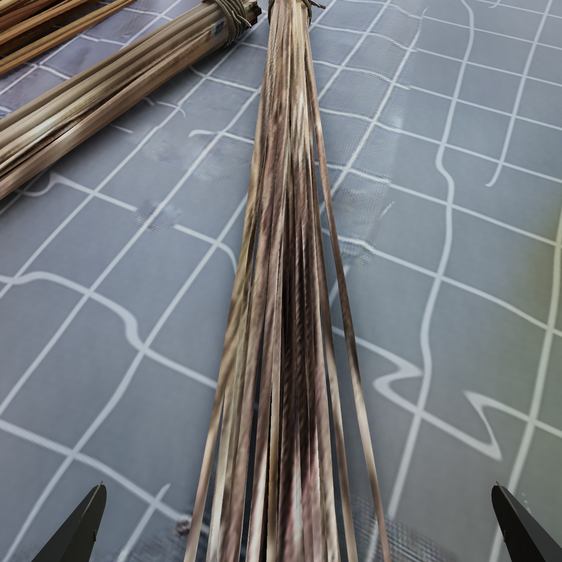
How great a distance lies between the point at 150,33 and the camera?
295mm

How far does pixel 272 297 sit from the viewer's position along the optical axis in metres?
0.183

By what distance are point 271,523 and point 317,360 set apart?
0.058 metres

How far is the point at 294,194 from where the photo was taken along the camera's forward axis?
0.218 meters

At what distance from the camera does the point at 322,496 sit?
0.149 metres

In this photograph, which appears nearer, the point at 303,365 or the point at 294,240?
the point at 303,365

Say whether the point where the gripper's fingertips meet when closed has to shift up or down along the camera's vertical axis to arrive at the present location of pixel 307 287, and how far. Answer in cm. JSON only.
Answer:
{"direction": "up", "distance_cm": 4.6}

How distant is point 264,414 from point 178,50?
250 millimetres

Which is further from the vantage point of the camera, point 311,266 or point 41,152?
point 41,152

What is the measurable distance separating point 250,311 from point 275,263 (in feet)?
0.079

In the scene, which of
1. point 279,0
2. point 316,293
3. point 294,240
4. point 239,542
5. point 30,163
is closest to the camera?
point 239,542

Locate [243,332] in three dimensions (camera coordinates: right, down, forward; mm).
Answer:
(-16, 21, 181)

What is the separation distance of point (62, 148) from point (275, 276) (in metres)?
0.160

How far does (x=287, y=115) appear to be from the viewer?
25.4 centimetres

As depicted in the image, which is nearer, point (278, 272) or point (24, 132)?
point (278, 272)

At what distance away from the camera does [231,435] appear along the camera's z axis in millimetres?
158

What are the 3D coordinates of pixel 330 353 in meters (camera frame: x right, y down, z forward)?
(0.021, 0.031, 0.185)

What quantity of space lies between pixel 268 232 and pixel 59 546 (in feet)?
0.473

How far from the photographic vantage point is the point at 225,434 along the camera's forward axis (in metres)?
0.153

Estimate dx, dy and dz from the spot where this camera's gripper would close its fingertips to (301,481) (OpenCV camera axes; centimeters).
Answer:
(0.3, 1.9, 2.0)

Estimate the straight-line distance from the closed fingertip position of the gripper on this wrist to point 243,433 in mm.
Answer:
37

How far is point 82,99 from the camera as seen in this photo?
0.261 meters

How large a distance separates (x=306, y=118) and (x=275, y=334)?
132 millimetres

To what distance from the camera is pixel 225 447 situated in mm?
150

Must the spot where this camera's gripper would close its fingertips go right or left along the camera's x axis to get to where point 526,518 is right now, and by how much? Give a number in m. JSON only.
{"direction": "right", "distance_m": 0.054}

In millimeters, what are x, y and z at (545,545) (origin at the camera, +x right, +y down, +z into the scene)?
(58, 58, 96)

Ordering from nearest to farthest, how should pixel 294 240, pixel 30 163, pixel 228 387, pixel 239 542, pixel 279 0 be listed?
pixel 239 542 < pixel 228 387 < pixel 294 240 < pixel 30 163 < pixel 279 0
